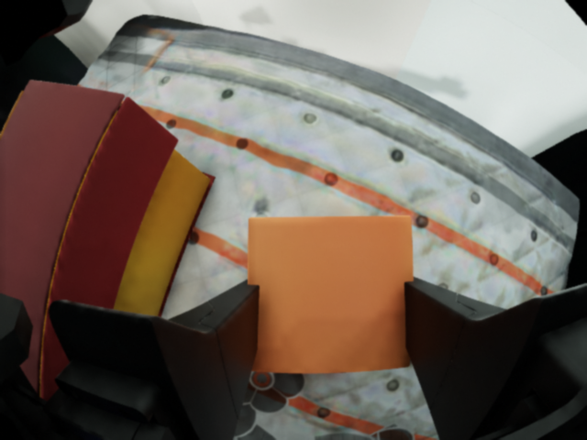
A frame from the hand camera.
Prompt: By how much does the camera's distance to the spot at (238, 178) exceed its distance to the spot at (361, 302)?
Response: approximately 8.6 centimetres

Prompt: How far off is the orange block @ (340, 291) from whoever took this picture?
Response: approximately 9.0 centimetres

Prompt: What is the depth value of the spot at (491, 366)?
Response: approximately 4.3 centimetres

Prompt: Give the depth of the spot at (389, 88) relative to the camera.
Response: approximately 17.7 centimetres

